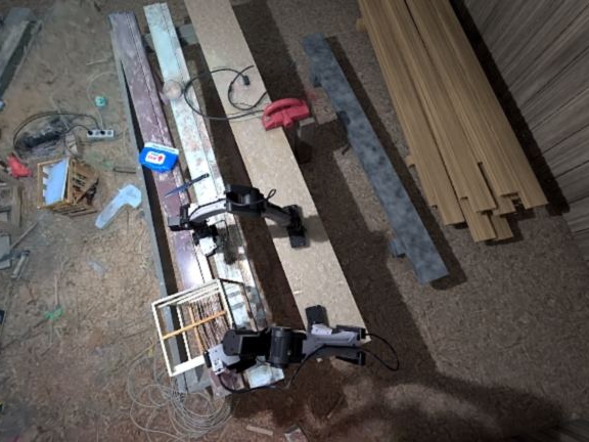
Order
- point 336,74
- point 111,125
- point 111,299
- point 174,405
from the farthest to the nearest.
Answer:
point 111,125, point 336,74, point 111,299, point 174,405

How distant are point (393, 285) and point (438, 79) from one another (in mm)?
1417

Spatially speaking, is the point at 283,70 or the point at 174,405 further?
the point at 283,70

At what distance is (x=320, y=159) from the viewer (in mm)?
1959

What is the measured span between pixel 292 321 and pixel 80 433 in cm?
131.6

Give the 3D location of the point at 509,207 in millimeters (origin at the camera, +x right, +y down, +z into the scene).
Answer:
(1291, -82, 1707)

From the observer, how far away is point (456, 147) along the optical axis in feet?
5.855

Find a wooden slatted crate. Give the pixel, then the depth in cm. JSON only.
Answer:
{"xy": [75, 166], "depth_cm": 182.4}

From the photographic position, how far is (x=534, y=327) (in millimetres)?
1737

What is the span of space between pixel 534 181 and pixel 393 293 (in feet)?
3.460

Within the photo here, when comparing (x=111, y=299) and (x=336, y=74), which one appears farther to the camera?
(x=336, y=74)

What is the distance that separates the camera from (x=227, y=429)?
1.591 m

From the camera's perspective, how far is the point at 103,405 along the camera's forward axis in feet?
5.376

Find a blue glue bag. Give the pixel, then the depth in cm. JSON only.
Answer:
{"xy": [165, 155], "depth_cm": 139.9}

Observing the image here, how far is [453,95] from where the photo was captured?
6.166 feet

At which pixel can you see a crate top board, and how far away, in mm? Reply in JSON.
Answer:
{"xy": [50, 197], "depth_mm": 1729}

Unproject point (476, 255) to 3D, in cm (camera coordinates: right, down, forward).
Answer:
(119.0, 22.5, 186.9)

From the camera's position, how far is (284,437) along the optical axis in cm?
157.8

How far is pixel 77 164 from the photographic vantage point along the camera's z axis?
184.7 cm

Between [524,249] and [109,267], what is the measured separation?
106.19 inches
